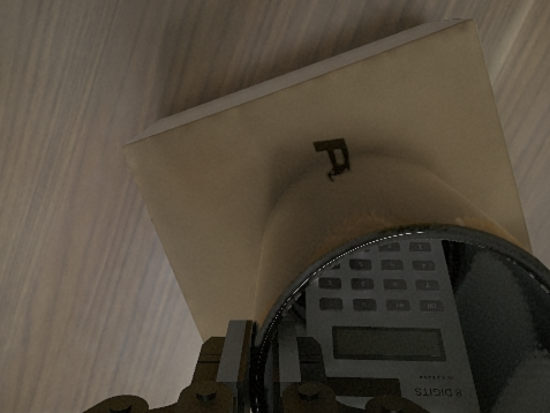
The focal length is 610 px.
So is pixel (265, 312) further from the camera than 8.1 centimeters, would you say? yes
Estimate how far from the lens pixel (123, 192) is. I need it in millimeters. 351 millimeters, roughly.
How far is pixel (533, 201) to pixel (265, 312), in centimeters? Around 24.5 centimeters, point to point.
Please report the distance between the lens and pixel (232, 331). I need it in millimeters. Pixel (232, 331) sits about 171 millimeters away.
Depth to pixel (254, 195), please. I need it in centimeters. Roughly 26.0 centimeters from the viewpoint.
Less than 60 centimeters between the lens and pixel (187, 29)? yes
